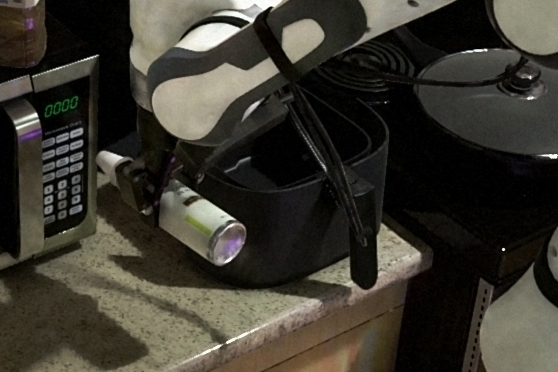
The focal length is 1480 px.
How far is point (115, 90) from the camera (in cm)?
209.7
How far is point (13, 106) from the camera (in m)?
1.62
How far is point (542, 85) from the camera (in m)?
1.90
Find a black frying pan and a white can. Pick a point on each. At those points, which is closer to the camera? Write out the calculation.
Black frying pan: at (523, 168), depth ≈ 181.5 cm
White can: at (177, 210), depth ≈ 160.9 cm
Comparison: 160.9 < 181.5
Answer: white can
